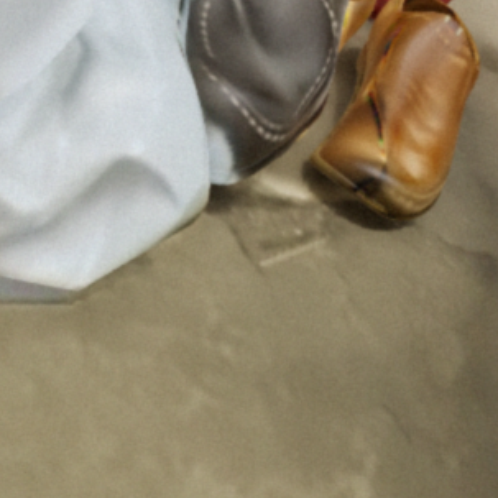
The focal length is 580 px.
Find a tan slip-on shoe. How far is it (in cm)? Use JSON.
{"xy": [413, 143], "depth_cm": 38.0}
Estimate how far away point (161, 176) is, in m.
0.219
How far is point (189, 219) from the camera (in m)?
0.246
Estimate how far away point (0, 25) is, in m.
0.140
